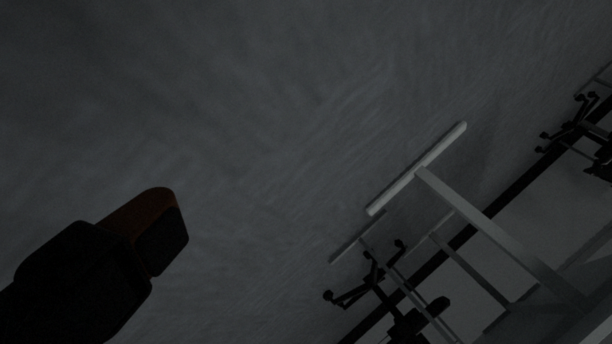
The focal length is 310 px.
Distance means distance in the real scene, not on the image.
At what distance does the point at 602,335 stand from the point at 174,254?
115.5 cm

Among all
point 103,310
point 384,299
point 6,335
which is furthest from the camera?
point 384,299

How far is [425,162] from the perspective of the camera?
1339 mm

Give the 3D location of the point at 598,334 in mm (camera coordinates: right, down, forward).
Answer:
(777, 433, 818)

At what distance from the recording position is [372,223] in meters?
1.498

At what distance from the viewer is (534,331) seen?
49.18 inches

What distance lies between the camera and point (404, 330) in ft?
5.114

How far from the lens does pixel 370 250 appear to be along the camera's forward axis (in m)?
1.462

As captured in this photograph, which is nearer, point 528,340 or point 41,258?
point 41,258

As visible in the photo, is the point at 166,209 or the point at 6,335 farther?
the point at 166,209

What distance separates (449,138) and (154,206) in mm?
1392

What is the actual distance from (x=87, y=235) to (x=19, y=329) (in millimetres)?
29

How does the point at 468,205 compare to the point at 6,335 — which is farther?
the point at 468,205

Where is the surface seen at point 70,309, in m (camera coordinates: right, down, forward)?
(-0.070, 0.041, 0.091)

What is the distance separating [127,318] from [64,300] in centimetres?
3.2

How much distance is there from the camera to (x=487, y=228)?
114.7 cm

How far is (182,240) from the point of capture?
0.131 m

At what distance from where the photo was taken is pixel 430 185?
1287 millimetres

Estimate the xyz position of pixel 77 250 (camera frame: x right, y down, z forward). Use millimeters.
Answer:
(-70, 24, 95)

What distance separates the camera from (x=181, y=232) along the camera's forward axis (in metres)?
0.129

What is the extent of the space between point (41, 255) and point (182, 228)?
0.148ft

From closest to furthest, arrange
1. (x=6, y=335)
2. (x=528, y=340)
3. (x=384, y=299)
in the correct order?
1. (x=6, y=335)
2. (x=528, y=340)
3. (x=384, y=299)

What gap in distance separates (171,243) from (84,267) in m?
0.034
